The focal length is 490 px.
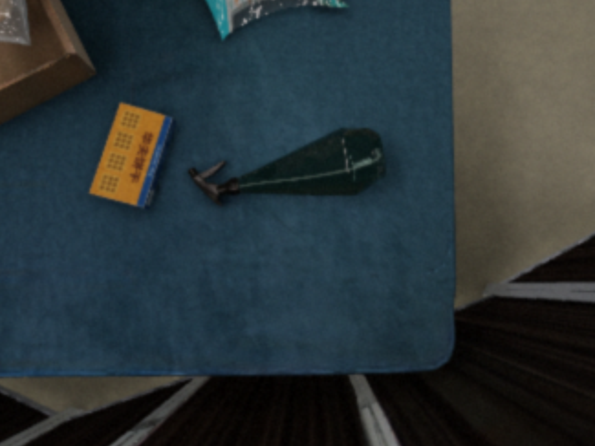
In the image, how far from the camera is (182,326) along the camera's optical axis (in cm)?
79.7

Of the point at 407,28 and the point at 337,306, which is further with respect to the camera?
the point at 407,28

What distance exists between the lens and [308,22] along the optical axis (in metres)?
0.859

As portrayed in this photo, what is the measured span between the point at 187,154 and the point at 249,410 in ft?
1.598

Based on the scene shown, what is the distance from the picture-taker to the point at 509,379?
686 mm

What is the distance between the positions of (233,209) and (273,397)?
42.4 centimetres

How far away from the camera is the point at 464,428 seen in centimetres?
57.8

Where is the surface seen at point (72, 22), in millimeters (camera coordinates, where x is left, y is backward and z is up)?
(395, -869, 347)

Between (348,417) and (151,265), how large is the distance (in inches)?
16.44

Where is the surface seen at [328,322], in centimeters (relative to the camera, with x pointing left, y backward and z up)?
(-5.0, -79.2, -16.7)

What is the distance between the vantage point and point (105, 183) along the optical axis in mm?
806

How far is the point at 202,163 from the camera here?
832mm

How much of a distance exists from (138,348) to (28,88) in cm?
45.2

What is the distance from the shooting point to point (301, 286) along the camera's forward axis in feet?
2.628

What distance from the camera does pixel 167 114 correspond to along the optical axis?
844mm

